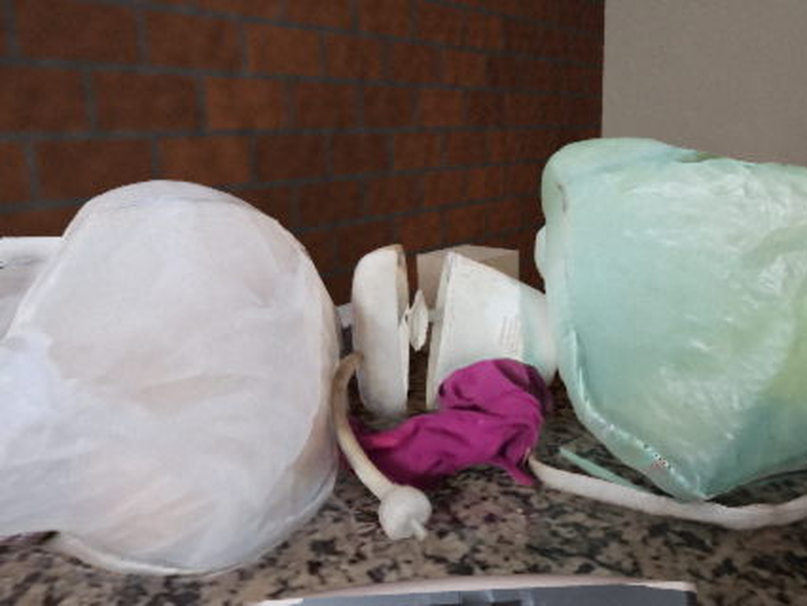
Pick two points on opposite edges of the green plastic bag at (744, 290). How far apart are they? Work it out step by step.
Physical size ≈ 18.8 cm
Edge pixels: (707, 499), (767, 163)
Apparent size = √((767 − 707)² + (499 − 163)²) = 341 px
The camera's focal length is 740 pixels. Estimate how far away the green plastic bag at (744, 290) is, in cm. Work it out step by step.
Distance from the camera = focal length × physical size ÷ apparent size = 740 × 18.8 ÷ 341 = 40.8 cm
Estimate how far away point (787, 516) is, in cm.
42.0
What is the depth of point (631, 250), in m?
0.425
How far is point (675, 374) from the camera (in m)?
0.428
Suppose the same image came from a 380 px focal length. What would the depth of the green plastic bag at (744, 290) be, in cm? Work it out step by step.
Distance from the camera = focal length × physical size ÷ apparent size = 380 × 18.8 ÷ 341 = 21.0 cm
